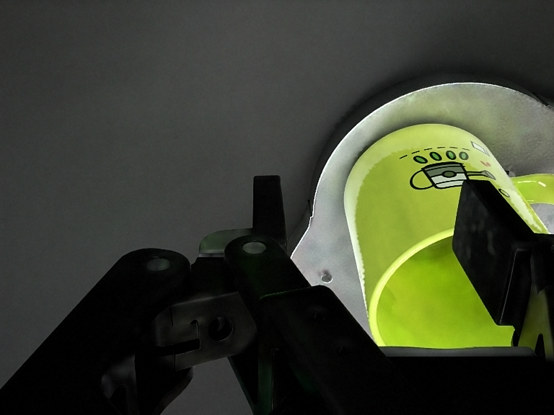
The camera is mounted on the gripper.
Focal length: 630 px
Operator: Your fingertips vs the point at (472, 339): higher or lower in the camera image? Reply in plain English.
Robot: In the camera image, the fingertips appear higher than the point at (472, 339).
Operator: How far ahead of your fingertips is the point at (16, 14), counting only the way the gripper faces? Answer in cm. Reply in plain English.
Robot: The along-axis distance from the fingertips to the point at (16, 14) works out to 16.5cm.
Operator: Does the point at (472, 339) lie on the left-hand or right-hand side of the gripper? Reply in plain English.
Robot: Measured against the claw, the point at (472, 339) lies right.
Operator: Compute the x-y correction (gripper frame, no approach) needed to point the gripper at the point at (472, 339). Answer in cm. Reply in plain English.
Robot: To line the gripper up with the point at (472, 339) in its own frame, it should move 7.1cm right and 11.2cm down.
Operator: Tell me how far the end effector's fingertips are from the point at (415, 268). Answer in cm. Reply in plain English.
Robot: The separation between the fingertips and the point at (415, 268) measures 18.6cm.
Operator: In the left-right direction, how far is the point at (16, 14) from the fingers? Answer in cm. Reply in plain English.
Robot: The lateral offset of the point at (16, 14) from the gripper fingertips is 14.6cm left.
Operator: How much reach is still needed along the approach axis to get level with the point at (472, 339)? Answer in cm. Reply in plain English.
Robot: Counting only the direction the gripper points, the point at (472, 339) is ahead of the jaw tips by 8.4cm.
